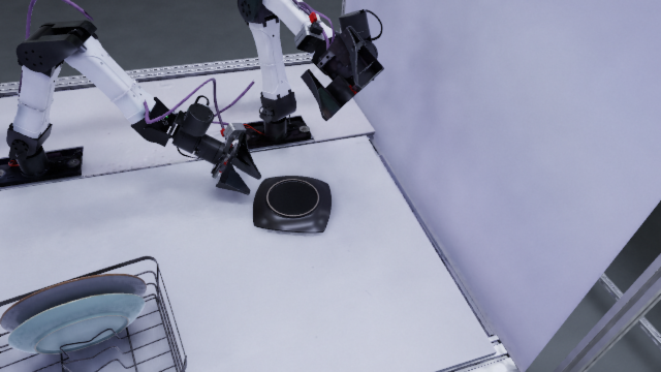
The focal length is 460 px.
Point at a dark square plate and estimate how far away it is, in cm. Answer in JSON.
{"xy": [274, 203], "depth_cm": 109.7}
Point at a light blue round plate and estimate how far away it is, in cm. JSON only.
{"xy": [42, 334], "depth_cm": 68.5}
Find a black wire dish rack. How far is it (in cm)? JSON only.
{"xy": [149, 257], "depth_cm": 85.1}
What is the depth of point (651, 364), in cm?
171.7
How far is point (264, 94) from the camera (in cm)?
120.2
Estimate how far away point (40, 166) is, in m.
1.115
